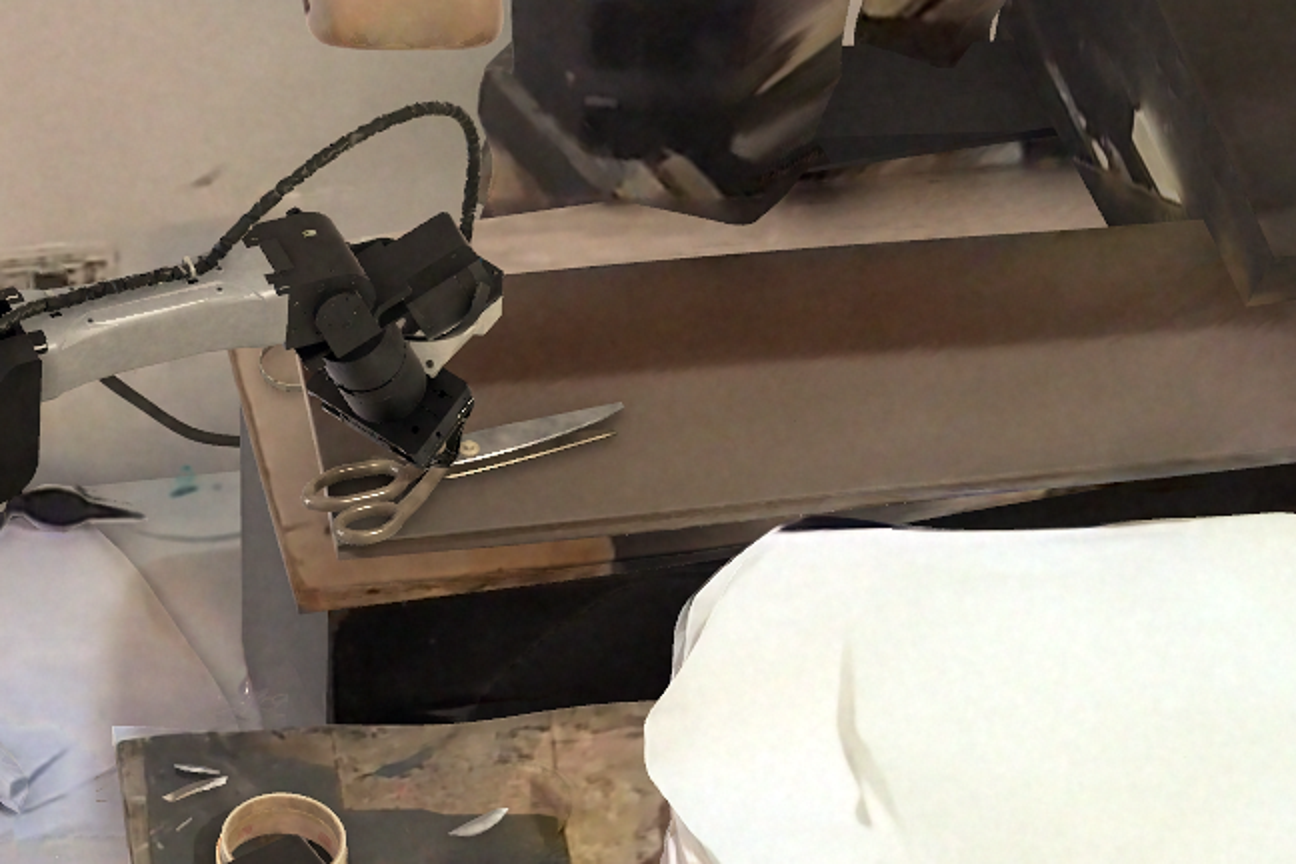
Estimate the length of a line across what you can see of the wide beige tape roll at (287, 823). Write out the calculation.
Real span ≈ 7.0 cm
Edge pixels: (234, 828), (333, 834)
Span in the image = √((333 - 234)² + (834 - 828)²) = 99 px
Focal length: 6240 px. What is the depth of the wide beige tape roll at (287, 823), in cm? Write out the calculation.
Depth = focal length · real span / span in the image = 6240 · 7.0 / 99 = 441.2 cm
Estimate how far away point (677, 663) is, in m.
4.354
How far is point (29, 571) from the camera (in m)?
5.131
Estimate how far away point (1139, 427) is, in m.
4.500
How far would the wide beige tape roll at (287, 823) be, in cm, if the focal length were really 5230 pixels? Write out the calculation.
Depth = focal length · real span / span in the image = 5230 · 7.0 / 99 = 369.8 cm
